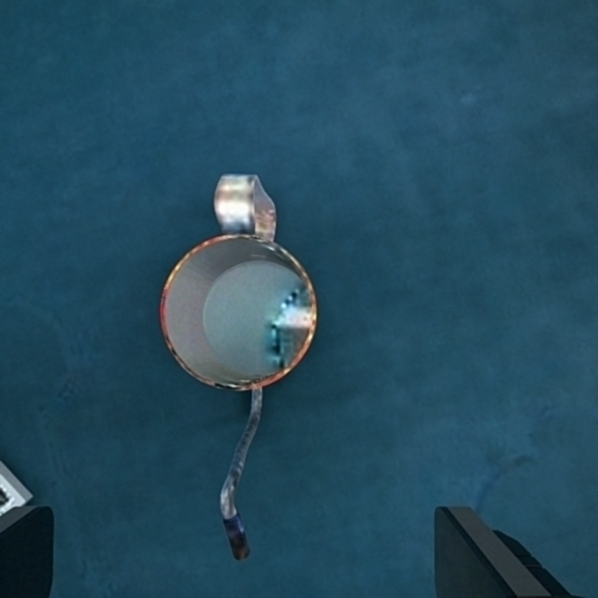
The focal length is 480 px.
Query: Find the real distance, not the image one, between the spot at pixel <362, 413> and the metal cup at <245, 283>.
(a) 10.0 centimetres
(b) 4.8 centimetres
Result: a
Query: Depth of the metal cup at <245, 283> from the viewer?
(a) 27.5 centimetres
(b) 60.2 centimetres
Result: a
Query: Camera-to-spot at pixel <465, 192> range?
(a) 42.0 centimetres
(b) 27.7 centimetres
(c) 18.3 centimetres
Result: b
Query: If I'm looking through this camera, how far away is the spot at pixel <358, 582>?
(a) 53.4 centimetres
(b) 26.7 centimetres
Result: b
Query: Give the depth of the spot at pixel <362, 413> relative to the camera.
(a) 27.2 centimetres
(b) 41.7 centimetres
Result: a
Query: Depth reading at the spot at pixel <368, 426>?
(a) 27.1 centimetres
(b) 14.7 centimetres
(c) 92.6 centimetres
(d) 50.1 centimetres
Result: a
Query: What depth would a depth sensor at the camera report for the spot at pixel <86, 241>?
(a) 49.9 centimetres
(b) 15.5 centimetres
(c) 27.8 centimetres
(d) 8.6 centimetres
Result: c
